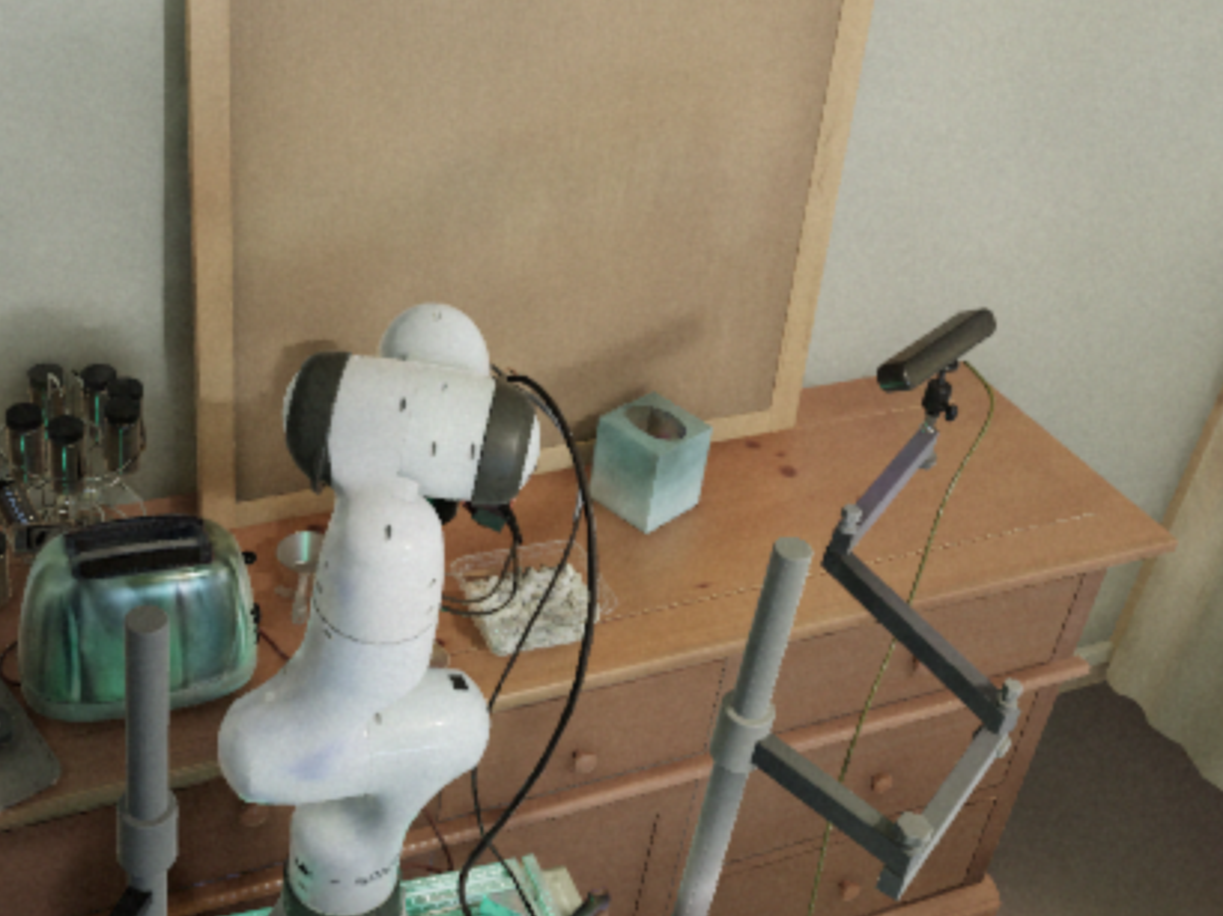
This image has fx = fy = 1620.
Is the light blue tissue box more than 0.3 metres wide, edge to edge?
no
